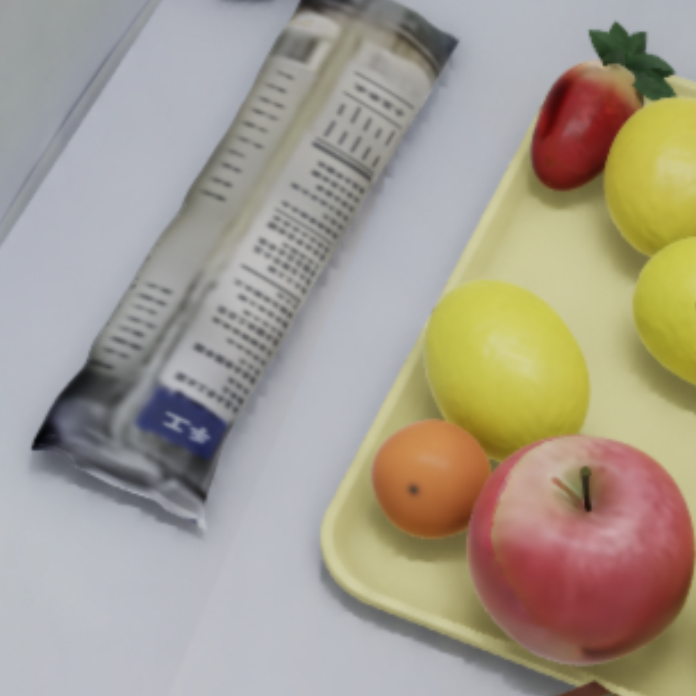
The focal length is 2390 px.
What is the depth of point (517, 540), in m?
0.841
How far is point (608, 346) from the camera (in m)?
0.976
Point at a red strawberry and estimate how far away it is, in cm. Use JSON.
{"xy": [578, 130], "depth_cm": 100.3}
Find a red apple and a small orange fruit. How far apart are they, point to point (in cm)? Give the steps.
Red apple: pixel (581, 537), depth ≈ 83.5 cm
Small orange fruit: pixel (426, 499), depth ≈ 88.6 cm
Offset in the image plane ≈ 5.0 cm
Depth offset = 88.6 - 83.5 = 5.1 cm
Distance = sqrt(offset in the image plane^2 + depth offset^2) = sqrt(5.0^2 + 5.1^2) = 7.1 cm
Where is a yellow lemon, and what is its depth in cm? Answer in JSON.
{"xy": [694, 160], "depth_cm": 96.4}
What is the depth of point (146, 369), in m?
0.938
